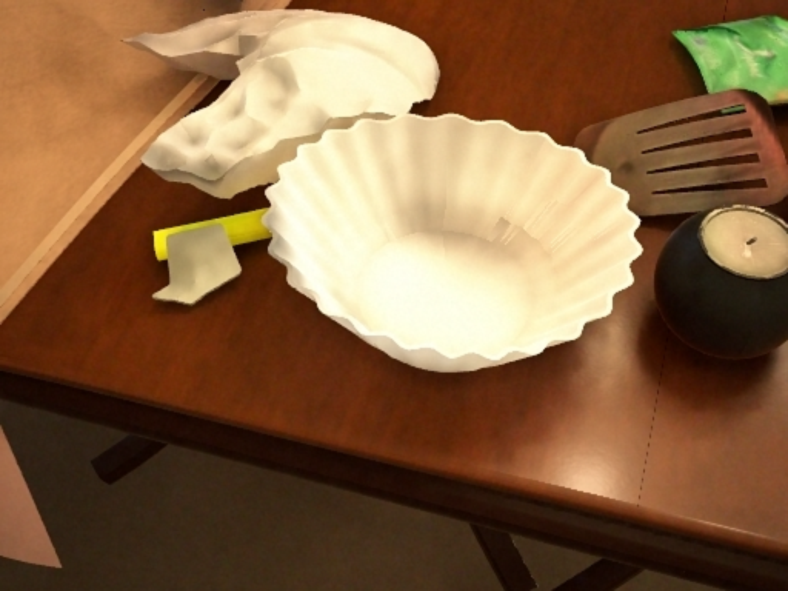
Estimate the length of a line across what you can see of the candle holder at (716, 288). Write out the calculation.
Real span ≈ 6.6 cm
Edge pixels: (721, 206), (721, 358)
Span in the image = 358 − 206 = 152 px
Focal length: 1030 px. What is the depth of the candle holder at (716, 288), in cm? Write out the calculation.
Depth = focal length × real span / span in the image = 1030 × 6.6 / 152 = 44.7 cm
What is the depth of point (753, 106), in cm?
51.4
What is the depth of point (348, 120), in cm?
51.4
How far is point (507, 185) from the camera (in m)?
0.500
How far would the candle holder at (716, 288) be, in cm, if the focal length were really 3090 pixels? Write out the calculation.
Depth = focal length × real span / span in the image = 3090 × 6.6 / 152 = 134.2 cm
